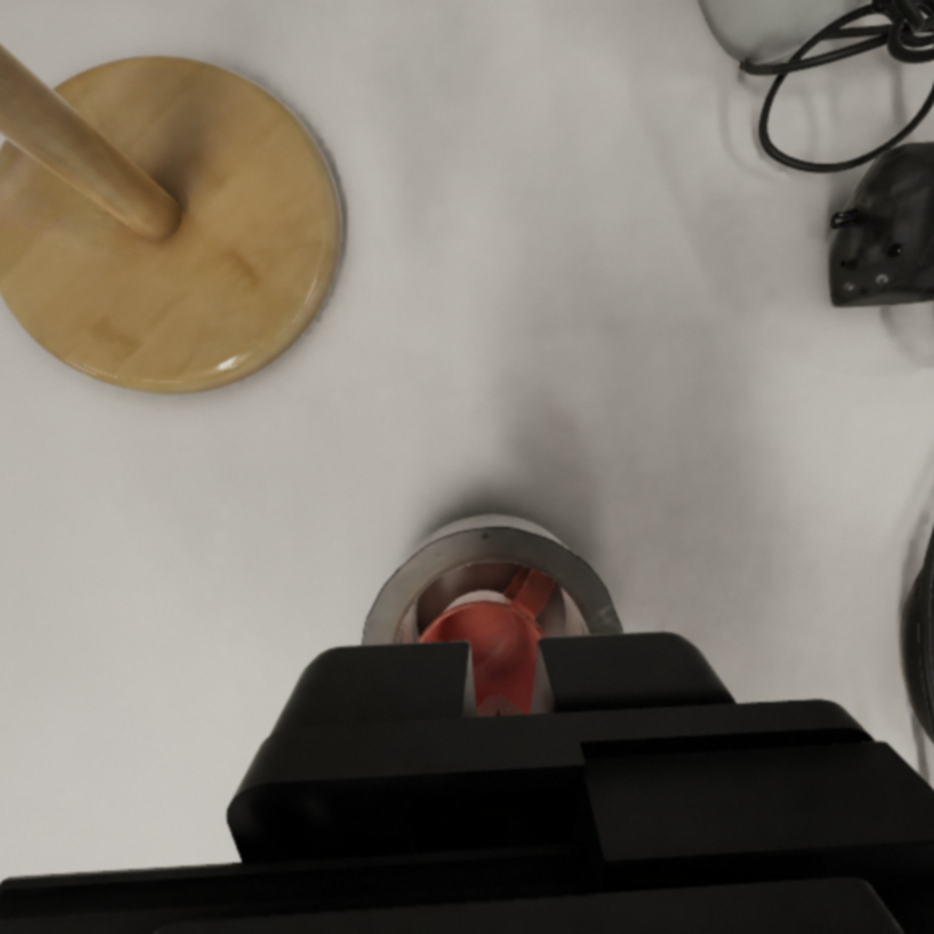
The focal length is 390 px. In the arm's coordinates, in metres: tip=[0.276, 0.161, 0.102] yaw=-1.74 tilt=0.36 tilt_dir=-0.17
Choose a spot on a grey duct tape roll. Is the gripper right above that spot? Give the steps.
Grey duct tape roll: at (539, 550)
Going straight down, the gripper lands at: (492, 646)
Gap right in the image ≈ 0.019 m
Gap up in the image ≈ 0.055 m
Image right, in the arm's axes = (cos(yaw), sin(yaw)) = (cos(-1.74), sin(-1.74)) = (-0.168, -0.986)
Image up, in the arm's axes = (-sin(yaw), cos(yaw)) = (0.986, -0.168)
Move = gap right · image right + gap up · image up = 0.019 · (-0.168, -0.986) + 0.055 · (0.986, -0.168) = (0.051, -0.028) m
New position = tip + move = (0.276, 0.161) + (0.051, -0.028) = (0.327, 0.133) m
Length of the move = √(0.051² + (-0.028)²) = 0.058 m
Lined up (within 0.02 m)? 0.058 ≥ 0.02, so no
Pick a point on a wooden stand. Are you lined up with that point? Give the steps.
Wooden stand: at (122, 260)
Going straight down, the gripper lands at: (492, 646)
Gap right in the image ≈ -0.167 m
Gap up in the image ≈ 0.192 m
Image right, in the arm's axes = (cos(yaw), sin(yaw)) = (cos(-1.74), sin(-1.74)) = (-0.168, -0.986)
Image up, in the arm's axes = (-sin(yaw), cos(yaw)) = (0.986, -0.168)
Move = gap right · image right + gap up · image up = -0.167 · (-0.168, -0.986) + 0.192 · (0.986, -0.168) = (0.217, 0.132) m
New position = tip + move = (0.276, 0.161) + (0.217, 0.132) = (0.493, 0.293) m
Length of the move = √(0.217² + 0.132²) = 0.254 m
Lined up (within 0.02 m)? 0.254 ≥ 0.02, so no
